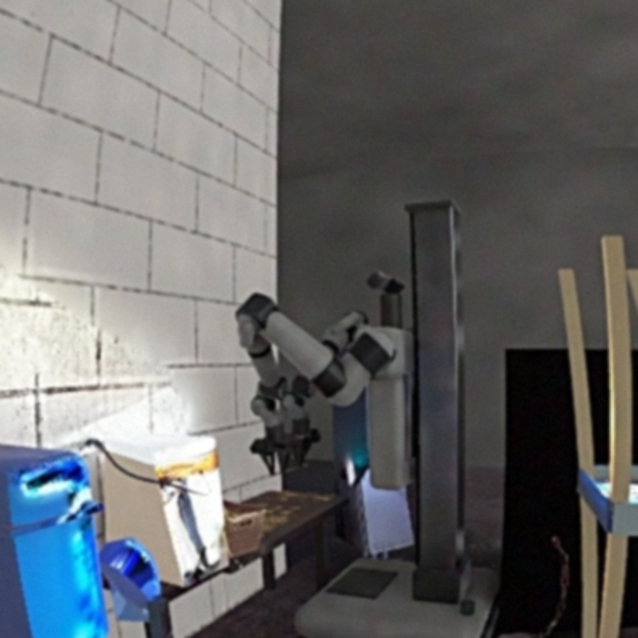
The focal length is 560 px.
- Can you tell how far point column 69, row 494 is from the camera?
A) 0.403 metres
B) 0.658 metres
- B
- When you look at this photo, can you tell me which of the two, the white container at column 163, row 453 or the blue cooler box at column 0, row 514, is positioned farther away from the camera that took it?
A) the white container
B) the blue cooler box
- A
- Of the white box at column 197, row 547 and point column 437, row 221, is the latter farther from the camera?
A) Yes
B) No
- A
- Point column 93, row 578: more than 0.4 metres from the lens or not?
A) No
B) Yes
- B
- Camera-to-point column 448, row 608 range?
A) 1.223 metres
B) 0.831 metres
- A
